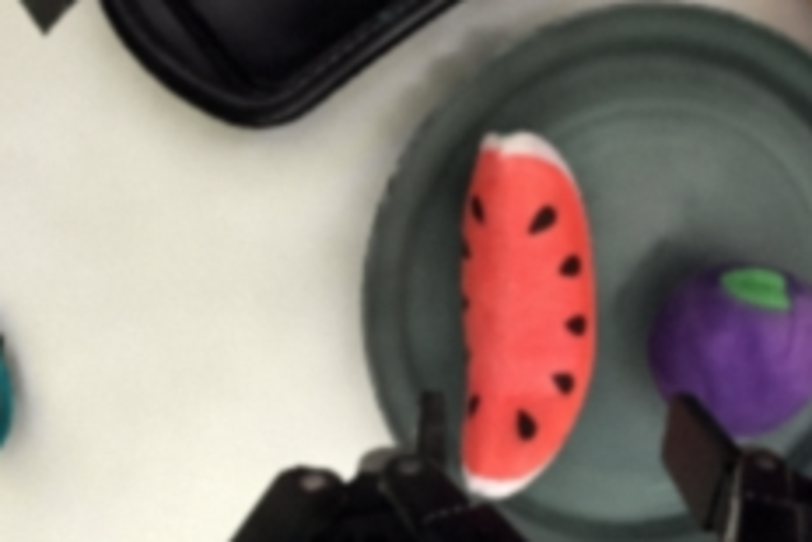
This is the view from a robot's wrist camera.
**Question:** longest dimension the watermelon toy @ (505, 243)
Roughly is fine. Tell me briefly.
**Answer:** Based on the photo, the length of the watermelon toy @ (505, 243) is estimated at 0.13 m.

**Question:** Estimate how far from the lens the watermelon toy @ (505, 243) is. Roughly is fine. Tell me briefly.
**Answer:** The estimated depth of the watermelon toy @ (505, 243) from the camera is 0.22 m.

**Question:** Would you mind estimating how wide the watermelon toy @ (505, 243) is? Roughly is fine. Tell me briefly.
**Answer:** In reality, the watermelon toy @ (505, 243) is 0.05 m wide.

